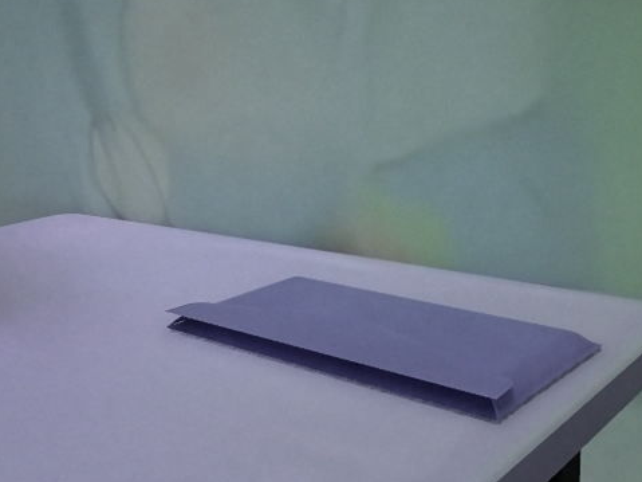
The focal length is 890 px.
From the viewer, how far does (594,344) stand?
1.495 ft

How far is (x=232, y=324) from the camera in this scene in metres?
0.492

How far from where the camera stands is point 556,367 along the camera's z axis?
0.426 m

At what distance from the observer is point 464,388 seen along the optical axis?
0.390 m

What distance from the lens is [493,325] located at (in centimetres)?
47.0

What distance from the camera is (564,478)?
505 mm

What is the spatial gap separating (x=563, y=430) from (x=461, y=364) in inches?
2.32

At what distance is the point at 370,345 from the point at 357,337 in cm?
1.4

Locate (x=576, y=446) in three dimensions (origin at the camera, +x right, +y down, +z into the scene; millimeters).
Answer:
(116, 93, 395)

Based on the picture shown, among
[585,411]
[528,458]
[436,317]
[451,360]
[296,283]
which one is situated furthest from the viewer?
[296,283]

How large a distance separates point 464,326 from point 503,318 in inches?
0.99

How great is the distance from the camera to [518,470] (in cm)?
34.7

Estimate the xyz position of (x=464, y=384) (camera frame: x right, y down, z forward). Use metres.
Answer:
(0.064, 0.064, 0.394)

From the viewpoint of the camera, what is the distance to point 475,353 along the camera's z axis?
43.1cm

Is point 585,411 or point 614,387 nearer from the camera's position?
point 585,411

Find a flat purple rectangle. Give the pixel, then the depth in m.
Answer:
[294,329], 0.478 m

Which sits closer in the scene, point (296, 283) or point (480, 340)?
point (480, 340)

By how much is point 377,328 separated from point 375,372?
3.9cm
